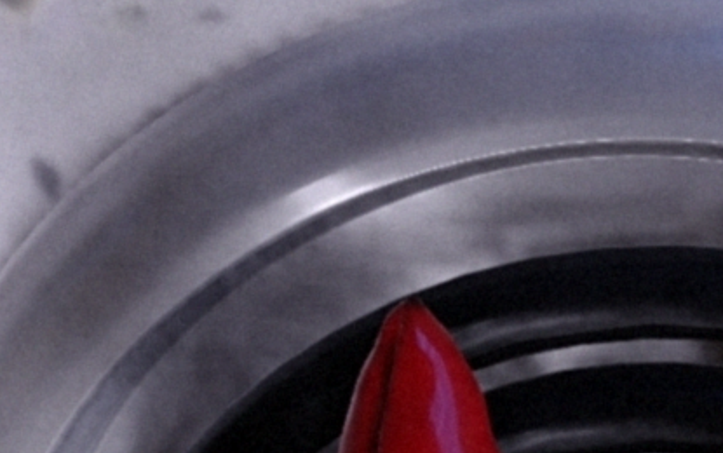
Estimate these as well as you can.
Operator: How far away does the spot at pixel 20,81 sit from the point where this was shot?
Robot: about 182 millimetres
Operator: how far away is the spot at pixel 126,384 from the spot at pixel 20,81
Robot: about 29 millimetres
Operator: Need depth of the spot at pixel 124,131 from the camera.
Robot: about 184 millimetres
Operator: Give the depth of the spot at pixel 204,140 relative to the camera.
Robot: about 176 millimetres
